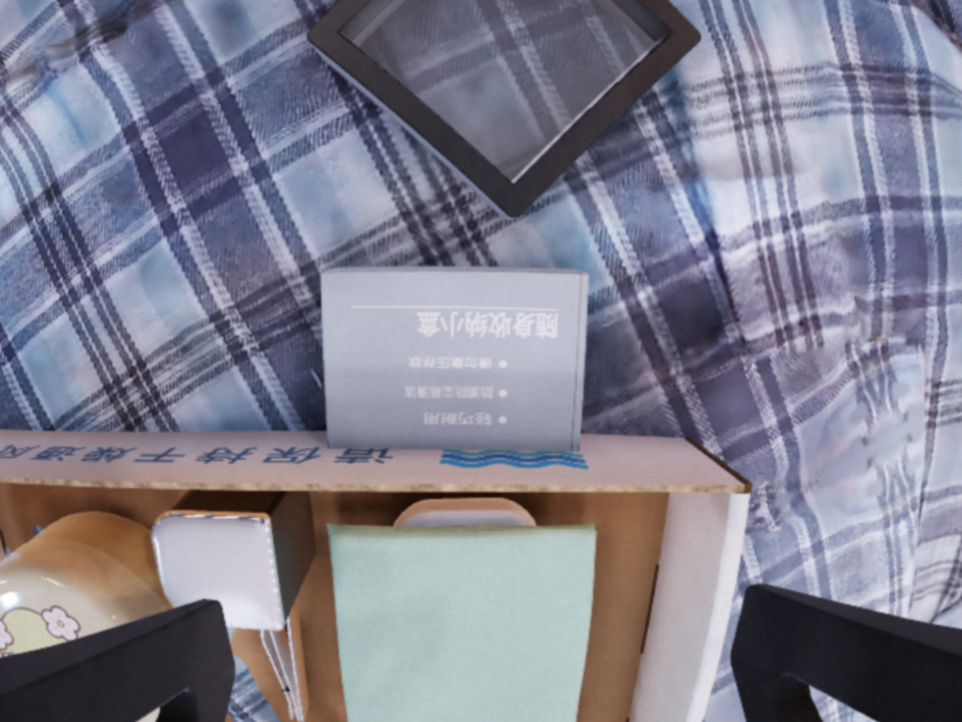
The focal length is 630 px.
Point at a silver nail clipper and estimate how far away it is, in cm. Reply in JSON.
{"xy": [289, 674], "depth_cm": 18.9}
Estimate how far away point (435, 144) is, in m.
0.138
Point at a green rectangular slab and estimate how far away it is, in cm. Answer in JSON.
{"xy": [420, 681], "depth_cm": 17.5}
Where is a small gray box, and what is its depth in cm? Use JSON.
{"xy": [463, 363], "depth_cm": 15.3}
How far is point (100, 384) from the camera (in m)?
0.172
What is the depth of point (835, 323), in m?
0.168
